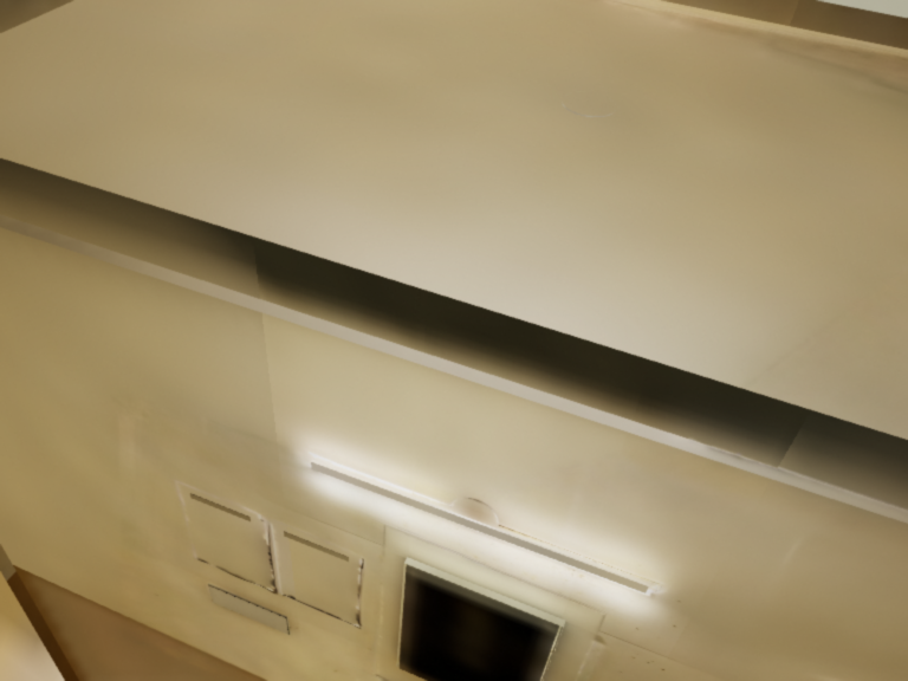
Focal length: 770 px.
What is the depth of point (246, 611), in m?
1.871
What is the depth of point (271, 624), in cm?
186.5
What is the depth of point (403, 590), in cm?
151.9
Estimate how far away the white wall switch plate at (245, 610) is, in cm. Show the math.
True size ~ 21.6 cm
Edges: (210, 592), (289, 626)
Apparent size = sqrt((289 - 210)**2 + (626 - 592)**2) = 86 px
Depth = focal length * true size / apparent size = 770 * 21.6 / 86 = 193.4 cm
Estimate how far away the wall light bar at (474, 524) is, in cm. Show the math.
True size ~ 60.1 cm
Edges: (311, 463), (647, 589)
Apparent size = sqrt((647 - 311)**2 + (589 - 463)**2) = 359 px
Depth = focal length * true size / apparent size = 770 * 60.1 / 359 = 128.9 cm
